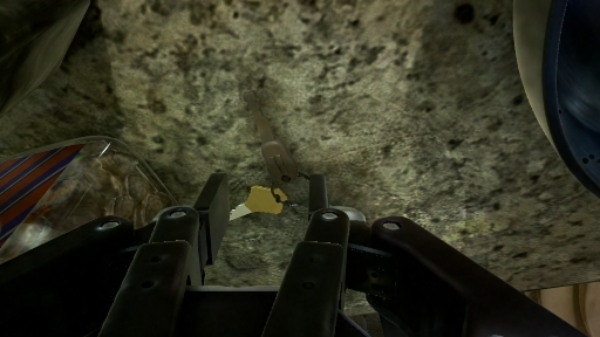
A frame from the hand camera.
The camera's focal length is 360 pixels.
(1) I'm trying to figure out if the spot at <232, 163> or the spot at <348, 81> is closer to the camera. Which? Tell me briefly.
Solution: The spot at <348, 81> is closer.
(2) Please identify which of the spot at <500, 136> and the spot at <586, 259> is nearest the camera. Tell me briefly.
Solution: The spot at <500, 136> is closer to the camera.
(3) What's the depth to the keys at <274, 162>? Tell me briefly.
Solution: 19.1 centimetres or so.
(4) Which is farther out, the spot at <233, 91> or the spot at <89, 317>? Tell me briefly.
Solution: The spot at <233, 91>.
(5) Report the depth value at the spot at <28, 309>. Tell me briefly.
Solution: Maybe 8.9 centimetres.
(6) I want to know how far the spot at <500, 136> is from the keys at <274, 162>. Tell me briefly.
Solution: My estimate is 11.6 centimetres.
